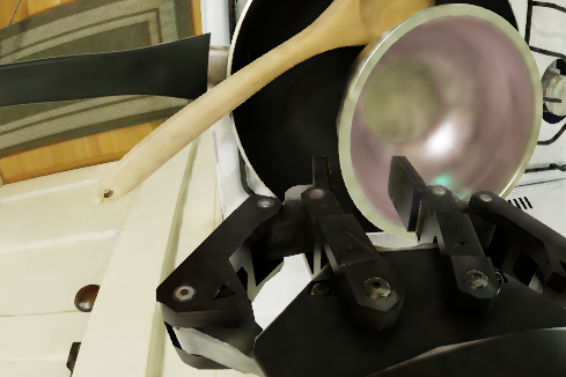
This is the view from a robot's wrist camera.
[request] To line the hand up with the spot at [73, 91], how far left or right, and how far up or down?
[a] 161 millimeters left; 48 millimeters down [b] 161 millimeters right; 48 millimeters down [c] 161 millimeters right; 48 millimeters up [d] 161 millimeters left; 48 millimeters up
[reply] [d] 161 millimeters left; 48 millimeters up
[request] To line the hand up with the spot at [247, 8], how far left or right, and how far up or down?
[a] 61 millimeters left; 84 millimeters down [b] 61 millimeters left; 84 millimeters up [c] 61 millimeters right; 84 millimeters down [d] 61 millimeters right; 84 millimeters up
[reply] [b] 61 millimeters left; 84 millimeters up
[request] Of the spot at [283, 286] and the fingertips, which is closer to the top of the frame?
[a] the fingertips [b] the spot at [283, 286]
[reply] [a] the fingertips
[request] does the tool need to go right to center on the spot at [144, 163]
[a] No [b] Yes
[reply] [a] No
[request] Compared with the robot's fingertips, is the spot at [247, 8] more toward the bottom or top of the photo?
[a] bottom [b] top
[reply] [b] top
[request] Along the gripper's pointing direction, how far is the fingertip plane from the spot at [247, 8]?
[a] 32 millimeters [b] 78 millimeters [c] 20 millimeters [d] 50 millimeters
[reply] [b] 78 millimeters
